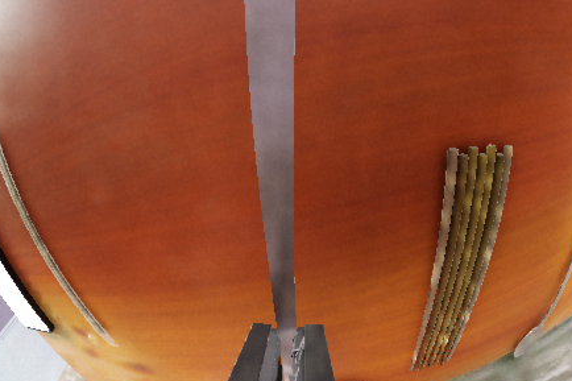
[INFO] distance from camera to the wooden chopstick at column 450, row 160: 13.9 cm
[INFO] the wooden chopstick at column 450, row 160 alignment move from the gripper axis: Right 8.3 cm and up 7.4 cm
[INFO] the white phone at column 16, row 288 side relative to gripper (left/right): Left
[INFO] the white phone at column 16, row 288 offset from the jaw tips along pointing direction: 8.3 cm
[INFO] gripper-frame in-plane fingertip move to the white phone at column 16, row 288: Left 28.9 cm and down 5.1 cm
